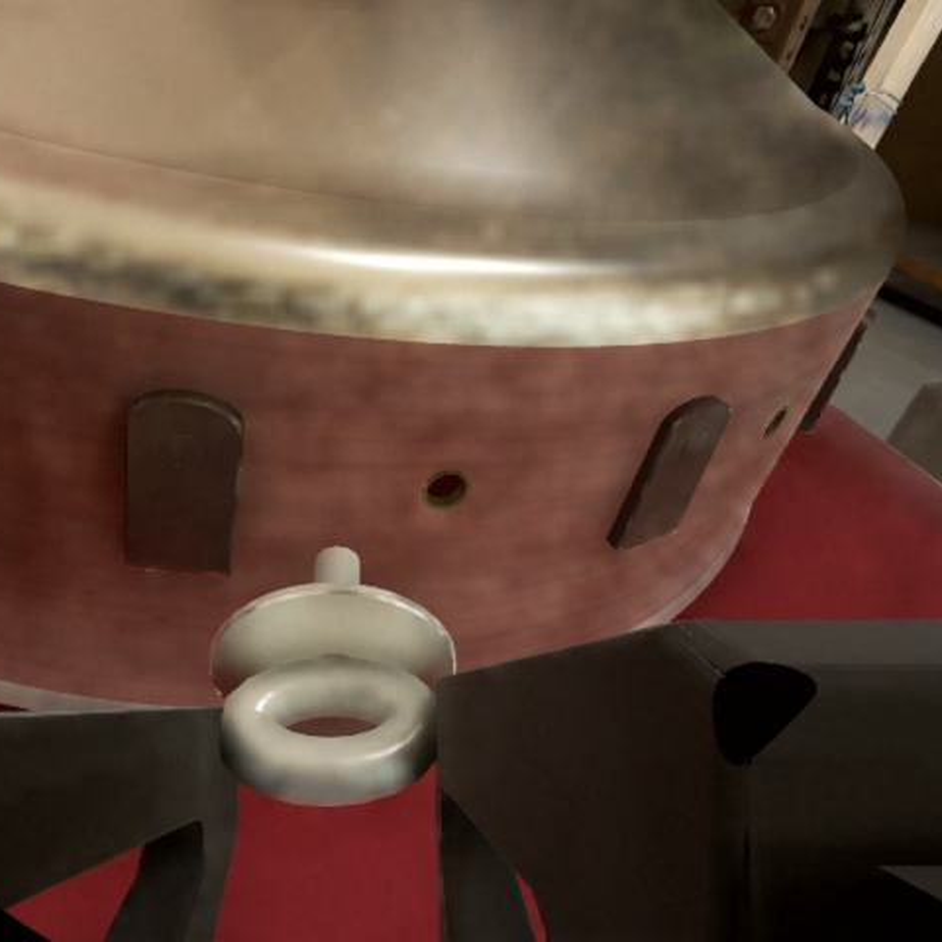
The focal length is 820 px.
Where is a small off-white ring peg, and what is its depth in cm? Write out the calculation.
Location: (303, 715)
Opposite edges: (225, 766), (437, 618)
Span in pixels = sqrt((437 - 225)^2 + (766 - 618)^2) = 259 px
Actual span: about 2.6 cm
Distance from the camera = focal length * actual span / span in pixels = 820 * 2.6 / 259 = 8.2 cm
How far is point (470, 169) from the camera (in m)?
0.119
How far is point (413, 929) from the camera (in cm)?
13.5
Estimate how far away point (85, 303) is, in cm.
10.0
